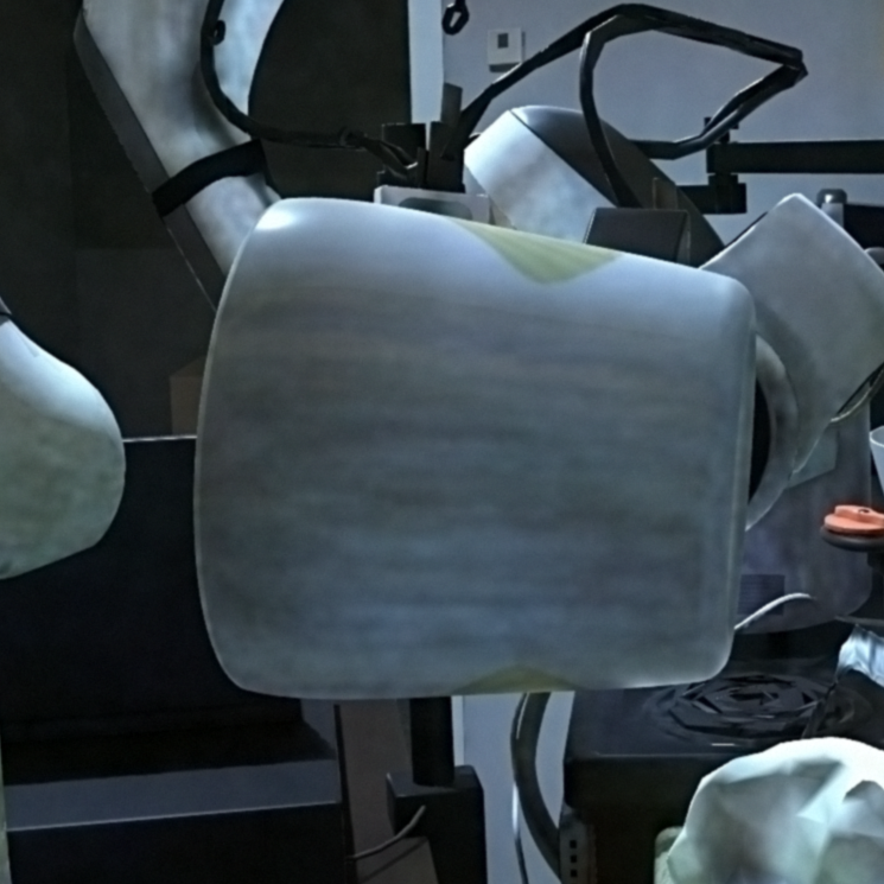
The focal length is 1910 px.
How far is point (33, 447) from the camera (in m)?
0.90
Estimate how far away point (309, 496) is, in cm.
35.6
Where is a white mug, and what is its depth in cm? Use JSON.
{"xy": [392, 474], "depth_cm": 35.6}
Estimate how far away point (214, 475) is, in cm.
35.8
